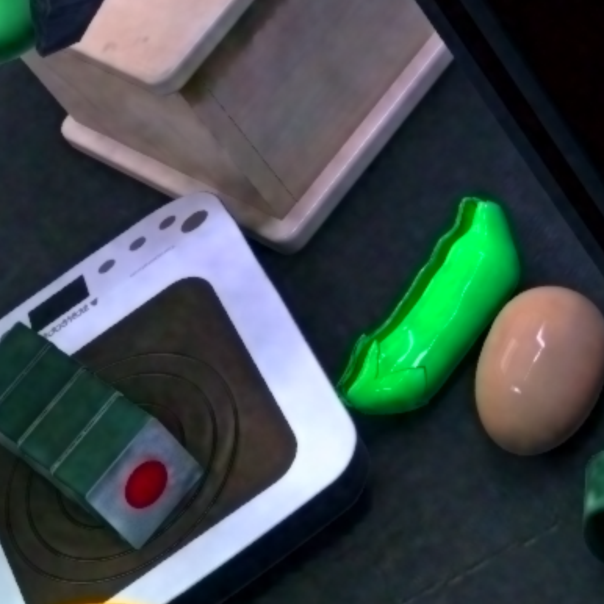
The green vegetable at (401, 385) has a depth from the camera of ninety-seven centimetres.
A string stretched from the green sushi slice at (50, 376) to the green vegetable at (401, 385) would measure thirteen centimetres.
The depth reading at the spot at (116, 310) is one hundred four centimetres.
